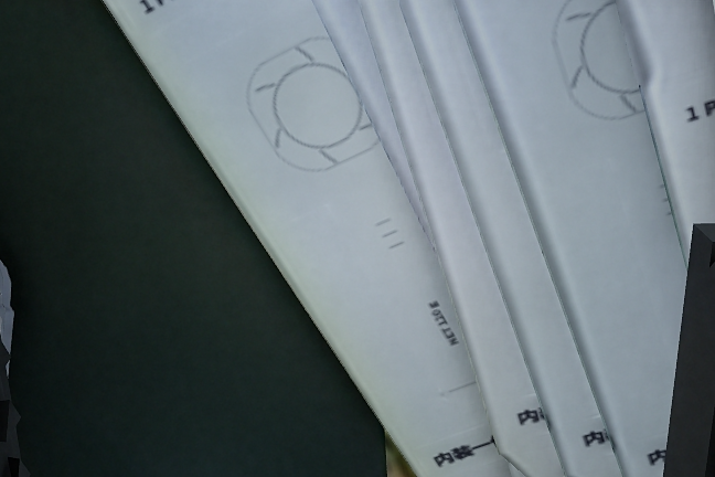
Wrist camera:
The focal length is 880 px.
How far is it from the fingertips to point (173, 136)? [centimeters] That's about 15.9 cm.
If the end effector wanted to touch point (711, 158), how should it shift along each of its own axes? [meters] The hand-frame displacement from the fingertips to point (711, 158) is 0.075 m right, 0.015 m down and 0.122 m forward.
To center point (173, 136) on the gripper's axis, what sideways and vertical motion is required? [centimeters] To line the gripper up with point (173, 136) in its own frame, it should move 4.7 cm left and 1.7 cm down.
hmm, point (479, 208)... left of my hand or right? Pretty sure it's right.
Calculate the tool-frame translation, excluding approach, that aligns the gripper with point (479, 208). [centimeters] The gripper should go 2.6 cm right and 2.9 cm down.
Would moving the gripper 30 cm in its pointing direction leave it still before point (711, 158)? no
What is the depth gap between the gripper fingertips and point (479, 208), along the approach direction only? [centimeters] It's 13.2 cm.
